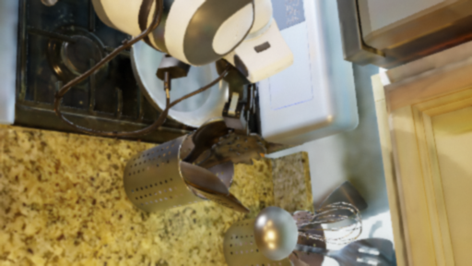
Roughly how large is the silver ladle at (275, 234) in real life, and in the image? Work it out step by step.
Physical span ≈ 8.9 cm
Opposite edges: (275, 206), (275, 260)
Span in pixels = 260 - 206 = 54 px
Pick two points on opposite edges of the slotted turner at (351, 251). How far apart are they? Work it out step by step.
Physical span ≈ 17.3 cm
Opposite edges: (301, 251), (392, 251)
Span in pixels = 392 - 301 = 91 px
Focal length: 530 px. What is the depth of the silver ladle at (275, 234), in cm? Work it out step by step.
Distance from the camera = focal length · physical span / span in pixels = 530 · 8.9 / 54 = 87.4 cm
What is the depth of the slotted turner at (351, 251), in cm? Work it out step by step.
Distance from the camera = focal length · physical span / span in pixels = 530 · 17.3 / 91 = 100.8 cm
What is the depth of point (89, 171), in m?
0.940
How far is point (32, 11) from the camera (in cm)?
96.0
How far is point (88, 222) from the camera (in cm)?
91.6
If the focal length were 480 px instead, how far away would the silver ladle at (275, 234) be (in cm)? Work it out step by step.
Distance from the camera = focal length · physical span / span in pixels = 480 · 8.9 / 54 = 79.1 cm
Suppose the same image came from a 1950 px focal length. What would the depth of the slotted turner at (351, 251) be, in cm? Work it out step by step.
Distance from the camera = focal length · physical span / span in pixels = 1950 · 17.3 / 91 = 370.7 cm
